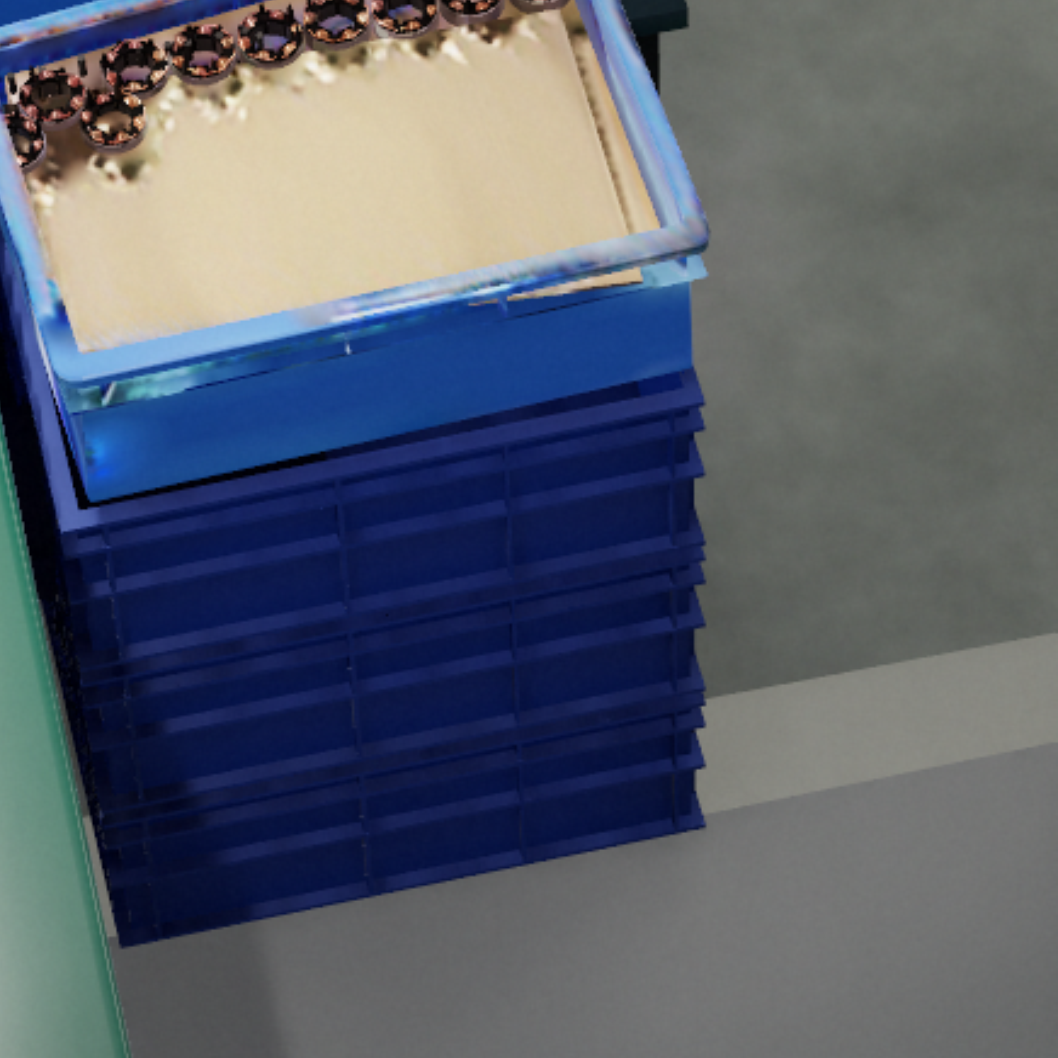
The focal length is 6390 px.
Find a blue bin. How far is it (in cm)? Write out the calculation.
Location: (406, 333)
Endpoints: (21, 290), (662, 105)
Span in pixels = √((662 - 21)² + (290 - 105)²) = 667 px
Actual span ≈ 47.0 cm
Depth = focal length × actual span / span in pixels = 6390 × 47.0 / 667 = 450.3 cm
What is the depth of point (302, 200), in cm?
449.0
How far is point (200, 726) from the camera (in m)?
4.755
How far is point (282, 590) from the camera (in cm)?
465.7
